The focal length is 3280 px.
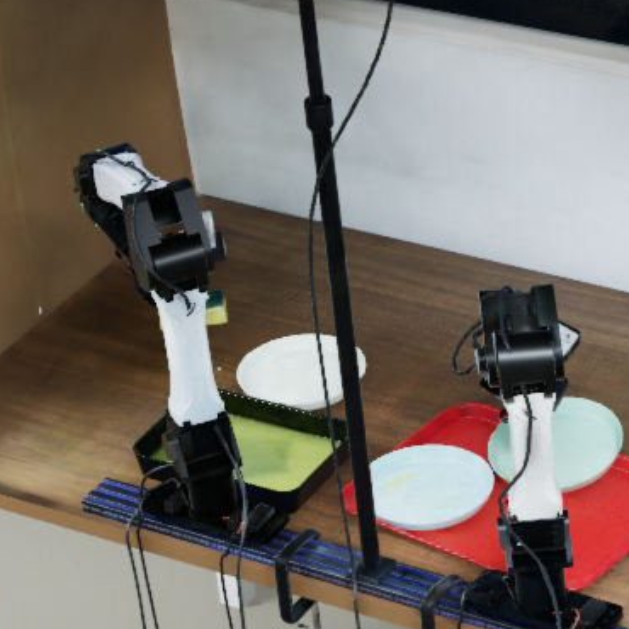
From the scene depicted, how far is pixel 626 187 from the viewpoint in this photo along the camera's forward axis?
4.702 meters

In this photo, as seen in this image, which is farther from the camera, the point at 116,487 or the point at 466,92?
the point at 466,92

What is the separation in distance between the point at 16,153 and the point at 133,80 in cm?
29.5

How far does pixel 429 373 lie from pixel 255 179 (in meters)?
0.583

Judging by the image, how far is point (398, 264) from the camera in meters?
4.928

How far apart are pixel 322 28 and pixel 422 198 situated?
29.7cm

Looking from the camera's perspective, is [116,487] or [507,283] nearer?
[116,487]

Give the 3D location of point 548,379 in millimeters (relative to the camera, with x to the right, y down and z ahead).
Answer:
(278, 78, 3892)

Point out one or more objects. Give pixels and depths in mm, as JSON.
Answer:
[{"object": "light blue plate", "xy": [451, 476], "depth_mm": 4418}]

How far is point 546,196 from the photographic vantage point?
4791 millimetres

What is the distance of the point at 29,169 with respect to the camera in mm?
4803

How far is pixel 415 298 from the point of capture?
483.9cm

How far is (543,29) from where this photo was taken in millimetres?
4692

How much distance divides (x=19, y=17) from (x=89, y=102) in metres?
0.243

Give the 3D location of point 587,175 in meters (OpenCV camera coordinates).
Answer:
(0.394, -0.200, 4.730)

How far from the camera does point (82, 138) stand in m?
4.901

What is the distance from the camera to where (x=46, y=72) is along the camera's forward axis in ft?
15.710
